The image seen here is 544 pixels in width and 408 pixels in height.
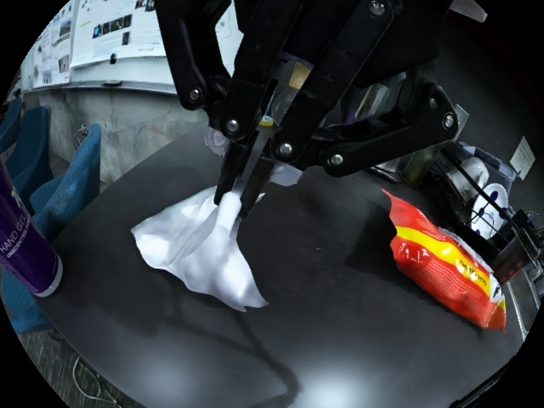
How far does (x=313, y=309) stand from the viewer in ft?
0.474

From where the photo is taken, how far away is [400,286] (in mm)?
180

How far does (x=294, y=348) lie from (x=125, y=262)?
15.0 cm

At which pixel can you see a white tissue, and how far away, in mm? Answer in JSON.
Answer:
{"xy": [196, 250], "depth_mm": 94}

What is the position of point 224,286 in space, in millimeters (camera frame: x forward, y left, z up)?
(94, 24, -43)

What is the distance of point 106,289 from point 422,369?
0.291m

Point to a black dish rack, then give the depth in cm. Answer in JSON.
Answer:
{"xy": [447, 206], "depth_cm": 30.6}

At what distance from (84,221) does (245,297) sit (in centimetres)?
18.4

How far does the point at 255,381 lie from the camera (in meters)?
0.094

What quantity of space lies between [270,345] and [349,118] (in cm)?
36.4

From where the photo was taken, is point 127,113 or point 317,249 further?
point 127,113

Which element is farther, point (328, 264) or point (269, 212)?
point (269, 212)

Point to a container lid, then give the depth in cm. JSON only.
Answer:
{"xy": [486, 155], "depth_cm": 25.0}

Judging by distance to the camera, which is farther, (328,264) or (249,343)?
(328,264)

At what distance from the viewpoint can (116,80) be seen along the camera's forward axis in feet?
2.164

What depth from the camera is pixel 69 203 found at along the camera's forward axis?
23.7cm

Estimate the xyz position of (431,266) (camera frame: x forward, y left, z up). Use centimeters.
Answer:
(15.1, -16.5, -6.5)

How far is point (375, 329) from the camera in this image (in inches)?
5.40

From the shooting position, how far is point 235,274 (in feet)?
0.306

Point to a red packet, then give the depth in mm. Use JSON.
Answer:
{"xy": [444, 252], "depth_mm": 155}

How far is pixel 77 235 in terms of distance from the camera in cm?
12.4
